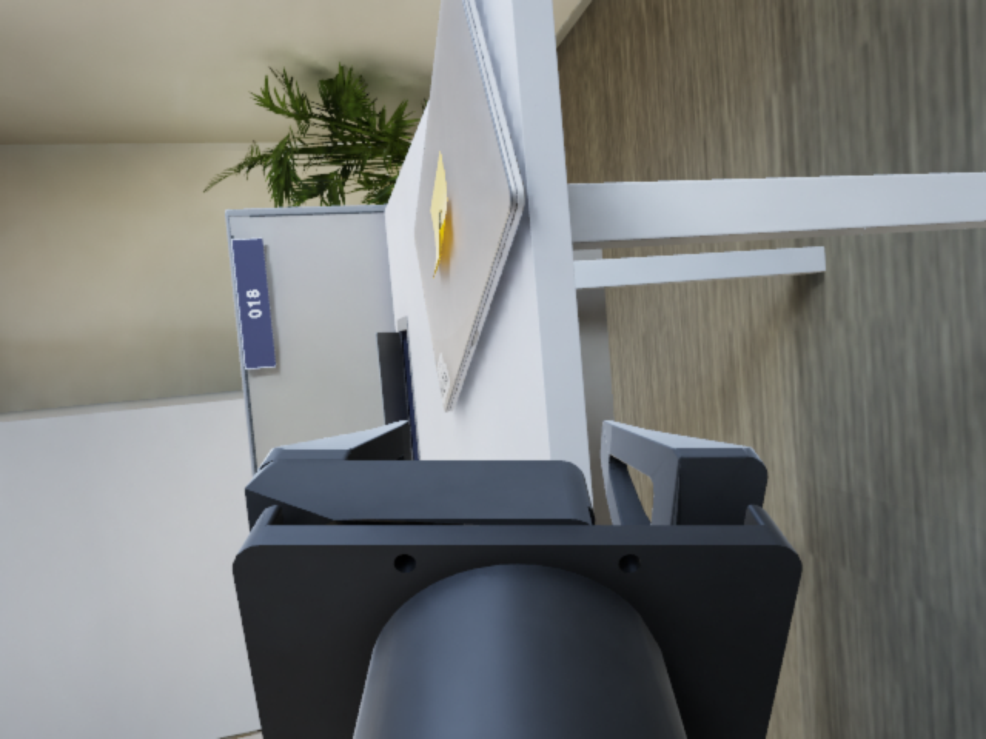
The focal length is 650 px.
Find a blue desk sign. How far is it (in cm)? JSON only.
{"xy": [256, 297], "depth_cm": 110.4}
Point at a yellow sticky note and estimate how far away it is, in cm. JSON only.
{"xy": [441, 194], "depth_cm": 52.9}
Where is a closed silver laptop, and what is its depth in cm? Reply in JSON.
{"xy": [461, 60], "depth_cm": 42.3}
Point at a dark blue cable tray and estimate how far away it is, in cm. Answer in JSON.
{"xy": [412, 410], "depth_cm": 110.2}
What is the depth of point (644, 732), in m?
0.090
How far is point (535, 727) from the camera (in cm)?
8.4
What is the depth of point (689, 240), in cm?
59.6
